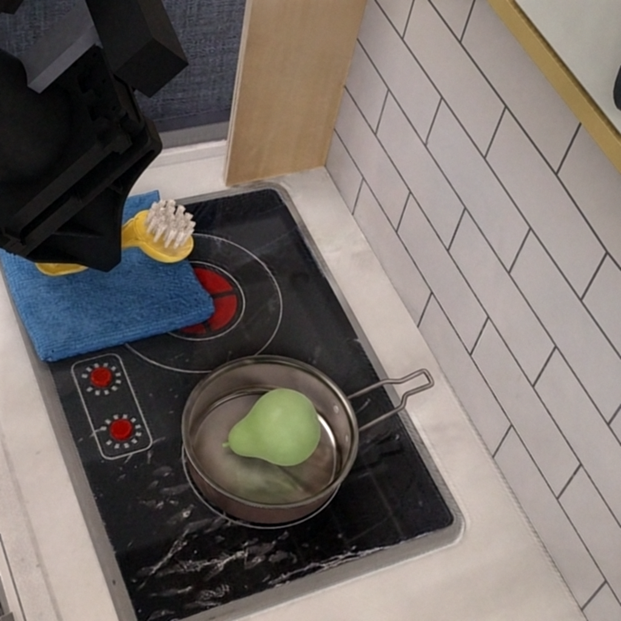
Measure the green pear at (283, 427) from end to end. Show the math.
Physical size ≈ 4.2 cm
Endpoints: (256, 457), (309, 400)
Size in the image = sqrt((309 - 256)^2 + (457 - 400)^2) = 78 px
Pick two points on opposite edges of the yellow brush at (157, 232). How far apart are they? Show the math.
Physical size ≈ 3.7 cm
Endpoints: (155, 259), (160, 200)
Size in the image = sqrt((160 - 155)^2 + (259 - 200)^2) = 59 px
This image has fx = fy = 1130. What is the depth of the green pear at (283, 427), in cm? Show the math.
Depth = focal length * physical size / size in the image = 1130 * 4.2 / 78 = 60.8 cm
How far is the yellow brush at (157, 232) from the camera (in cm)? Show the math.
Depth = focal length * physical size / size in the image = 1130 * 3.7 / 59 = 70.9 cm
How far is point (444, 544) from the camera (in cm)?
61.3
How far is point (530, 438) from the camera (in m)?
0.614
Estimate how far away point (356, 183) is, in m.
0.743
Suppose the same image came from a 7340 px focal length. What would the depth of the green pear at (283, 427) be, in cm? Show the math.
Depth = focal length * physical size / size in the image = 7340 * 4.2 / 78 = 395.2 cm
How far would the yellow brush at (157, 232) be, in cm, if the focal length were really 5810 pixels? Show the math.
Depth = focal length * physical size / size in the image = 5810 * 3.7 / 59 = 364.4 cm
